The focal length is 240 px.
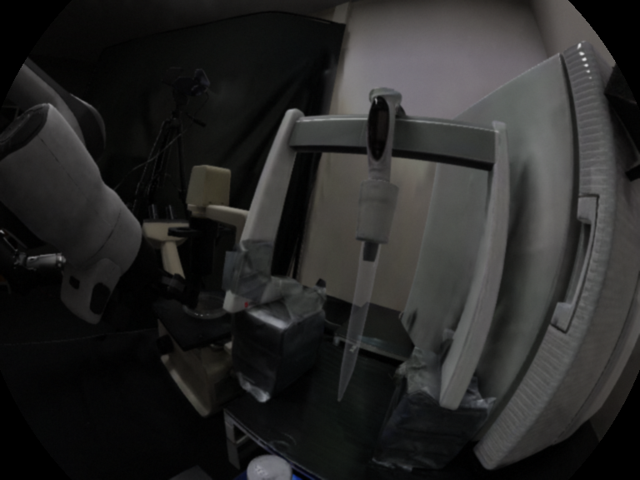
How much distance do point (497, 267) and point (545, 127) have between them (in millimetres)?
160

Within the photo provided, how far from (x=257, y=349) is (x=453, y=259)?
0.997 feet

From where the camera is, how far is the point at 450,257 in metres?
0.328

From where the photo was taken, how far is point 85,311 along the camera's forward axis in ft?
0.449

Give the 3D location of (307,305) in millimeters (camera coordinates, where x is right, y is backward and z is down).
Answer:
(-18, -326, 92)

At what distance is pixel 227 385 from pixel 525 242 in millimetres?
505

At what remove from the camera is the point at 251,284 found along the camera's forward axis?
0.925 feet

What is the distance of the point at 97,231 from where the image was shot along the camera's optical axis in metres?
0.142

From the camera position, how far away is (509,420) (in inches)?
4.84

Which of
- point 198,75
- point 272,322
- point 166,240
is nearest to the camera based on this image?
point 272,322

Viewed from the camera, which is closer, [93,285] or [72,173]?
[72,173]

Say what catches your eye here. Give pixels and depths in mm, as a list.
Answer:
- stand (436,430): 156 mm

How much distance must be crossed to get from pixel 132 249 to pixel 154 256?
2.18 inches

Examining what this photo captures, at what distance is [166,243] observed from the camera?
492 millimetres

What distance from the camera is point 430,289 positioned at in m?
0.379

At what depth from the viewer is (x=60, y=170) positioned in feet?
0.294

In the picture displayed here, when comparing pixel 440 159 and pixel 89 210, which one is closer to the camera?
pixel 89 210

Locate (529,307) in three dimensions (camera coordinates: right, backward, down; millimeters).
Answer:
(193, -153, 62)
